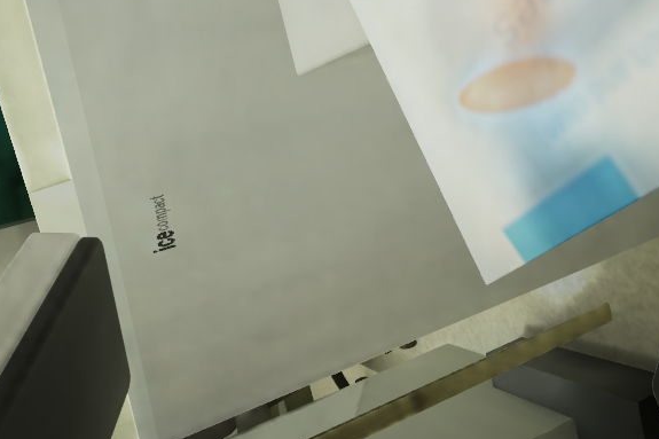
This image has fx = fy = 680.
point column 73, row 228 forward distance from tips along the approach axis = 27.4 cm.
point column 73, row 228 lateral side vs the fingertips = Left.
